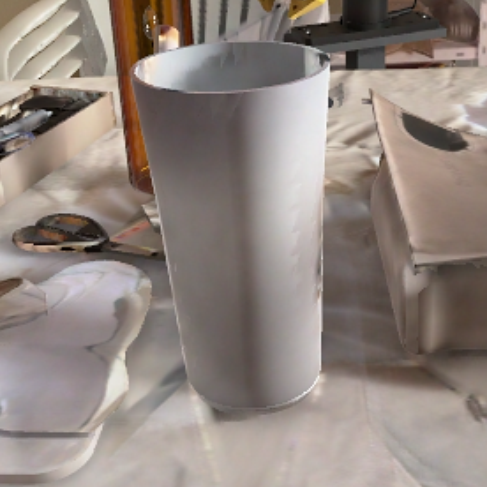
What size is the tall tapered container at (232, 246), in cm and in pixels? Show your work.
Actual span ≈ 21.5 cm
Edge pixels: (229, 40), (229, 412)
Apparent span = 412 − 40 = 372 px
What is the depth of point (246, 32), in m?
1.741
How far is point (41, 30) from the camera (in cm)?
168.9
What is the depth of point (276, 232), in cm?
50.5
